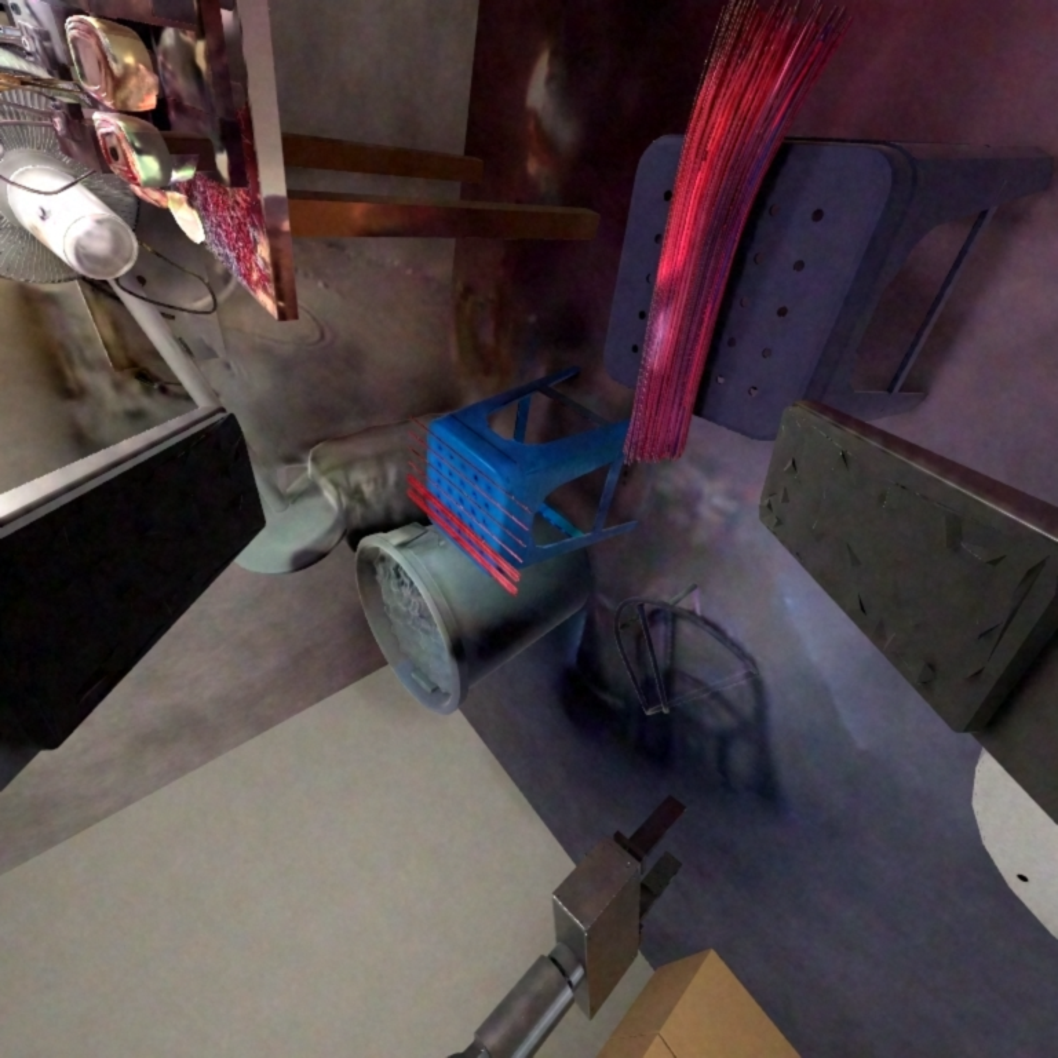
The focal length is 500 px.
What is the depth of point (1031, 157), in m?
0.58
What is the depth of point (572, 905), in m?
0.47
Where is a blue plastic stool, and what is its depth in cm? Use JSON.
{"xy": [591, 448], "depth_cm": 103.4}
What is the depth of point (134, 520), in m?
0.06
